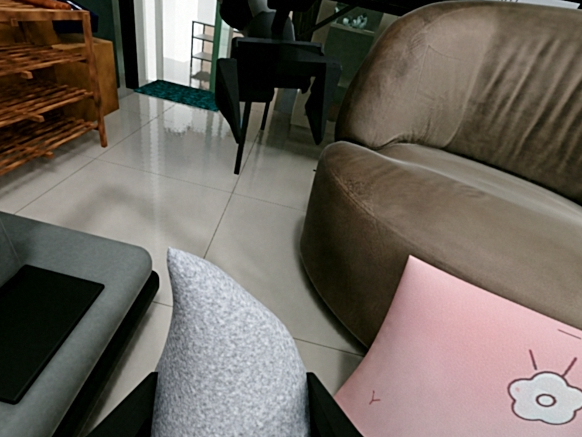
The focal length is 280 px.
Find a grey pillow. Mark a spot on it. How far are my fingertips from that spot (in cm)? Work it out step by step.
Where the fingertips would meet: at (232, 382), depth ≈ 11.2 cm
Grey pillow: at (228, 376), depth ≈ 8.5 cm
Ahead = object depth - fingertip depth = 8.5 - 11.2 = -2.7 cm
Right of the fingertips ≈ 0.0 cm
Down from the fingertips ≈ -1.6 cm
Total distance = √(ahead² + right² + down²) = √((-2.7)² + 0.0² + (-1.6)²) = 3.1 cm
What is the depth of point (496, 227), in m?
0.463
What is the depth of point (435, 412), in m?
0.404
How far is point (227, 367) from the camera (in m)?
0.086
